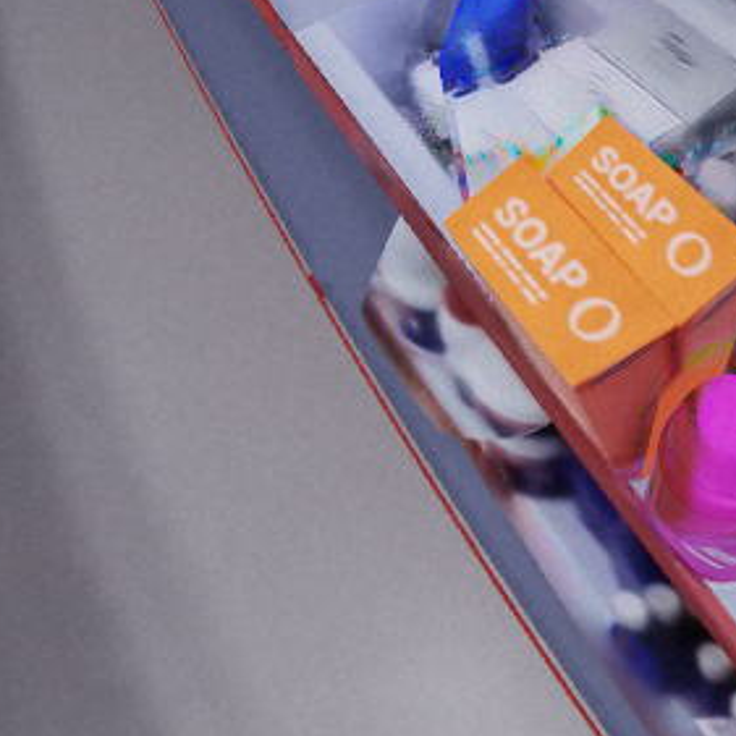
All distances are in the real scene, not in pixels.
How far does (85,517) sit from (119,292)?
32.4 centimetres

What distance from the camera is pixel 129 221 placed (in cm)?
120.9

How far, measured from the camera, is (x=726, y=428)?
0.32m

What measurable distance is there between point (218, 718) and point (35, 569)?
0.980 ft

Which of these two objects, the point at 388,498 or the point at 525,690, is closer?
the point at 525,690

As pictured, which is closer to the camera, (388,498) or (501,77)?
(501,77)

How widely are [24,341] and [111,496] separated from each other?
289 millimetres

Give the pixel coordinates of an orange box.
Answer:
(574, 292)

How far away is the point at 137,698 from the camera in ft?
2.90

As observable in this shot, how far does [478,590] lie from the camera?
2.857 ft

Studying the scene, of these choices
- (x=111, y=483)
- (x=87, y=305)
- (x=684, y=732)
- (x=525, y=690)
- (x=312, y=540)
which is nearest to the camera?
(x=684, y=732)

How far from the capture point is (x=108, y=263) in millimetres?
1179

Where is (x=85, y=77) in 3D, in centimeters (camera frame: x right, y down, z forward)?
(-51.4, -49.9, 139.9)

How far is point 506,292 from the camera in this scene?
343 millimetres

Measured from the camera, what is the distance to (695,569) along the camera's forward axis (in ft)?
1.39

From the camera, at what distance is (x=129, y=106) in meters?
1.33

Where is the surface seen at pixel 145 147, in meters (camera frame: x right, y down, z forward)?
(-0.355, -0.335, 1.277)

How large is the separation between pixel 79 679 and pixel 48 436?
321mm
